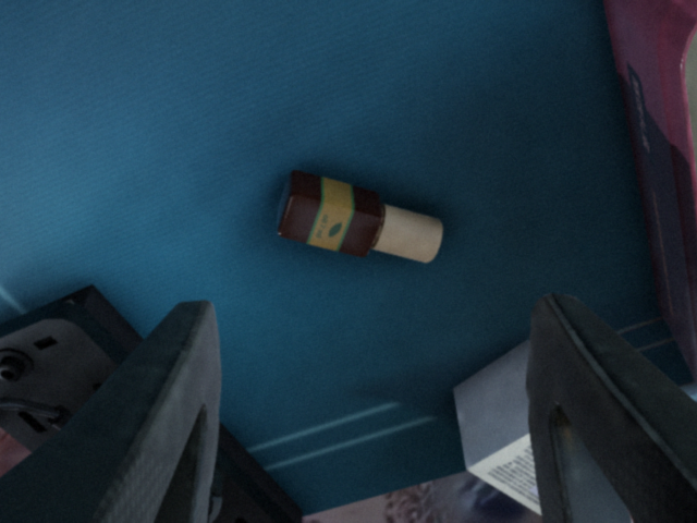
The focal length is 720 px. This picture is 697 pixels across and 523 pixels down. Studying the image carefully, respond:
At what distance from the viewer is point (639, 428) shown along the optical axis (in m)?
0.07

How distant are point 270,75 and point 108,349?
126 mm

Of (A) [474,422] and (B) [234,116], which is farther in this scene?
(A) [474,422]

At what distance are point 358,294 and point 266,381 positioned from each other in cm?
6.7

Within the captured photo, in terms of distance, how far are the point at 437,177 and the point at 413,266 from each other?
4.2 centimetres

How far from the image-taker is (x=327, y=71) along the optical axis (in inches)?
9.30

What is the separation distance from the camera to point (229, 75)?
0.777 ft

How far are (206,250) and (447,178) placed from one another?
0.10m

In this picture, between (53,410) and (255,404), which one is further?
(255,404)

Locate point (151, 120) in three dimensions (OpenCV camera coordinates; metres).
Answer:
(-0.068, -0.049, 0.247)

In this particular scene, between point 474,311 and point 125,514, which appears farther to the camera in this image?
point 474,311

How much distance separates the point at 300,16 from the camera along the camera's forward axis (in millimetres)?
225

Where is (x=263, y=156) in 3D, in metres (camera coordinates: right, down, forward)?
(-0.031, -0.038, 0.256)

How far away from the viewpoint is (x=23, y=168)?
0.26 m

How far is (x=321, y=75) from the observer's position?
0.24m

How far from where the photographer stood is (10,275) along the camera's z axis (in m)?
0.29

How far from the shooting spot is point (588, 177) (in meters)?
0.26
